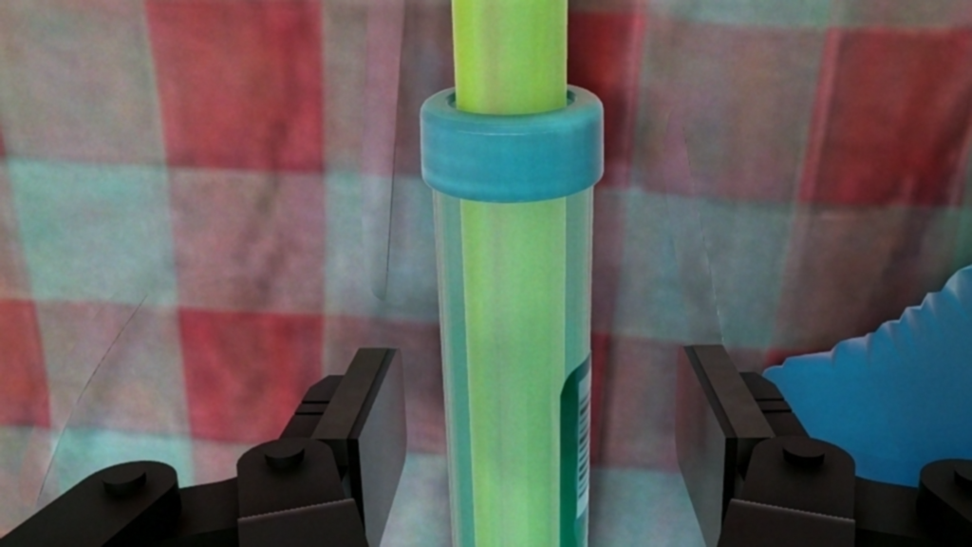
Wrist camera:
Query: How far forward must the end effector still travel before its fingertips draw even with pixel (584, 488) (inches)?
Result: 0.3 in.
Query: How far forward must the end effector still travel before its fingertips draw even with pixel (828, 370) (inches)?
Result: 0.7 in.
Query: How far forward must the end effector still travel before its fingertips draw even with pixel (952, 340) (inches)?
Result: 0.5 in.
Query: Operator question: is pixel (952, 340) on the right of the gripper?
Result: Yes.
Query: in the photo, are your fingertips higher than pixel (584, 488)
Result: Yes.
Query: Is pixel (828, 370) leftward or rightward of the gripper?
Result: Right.
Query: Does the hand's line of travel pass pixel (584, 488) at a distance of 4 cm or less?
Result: Yes.
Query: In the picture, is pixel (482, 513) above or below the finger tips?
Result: Below.
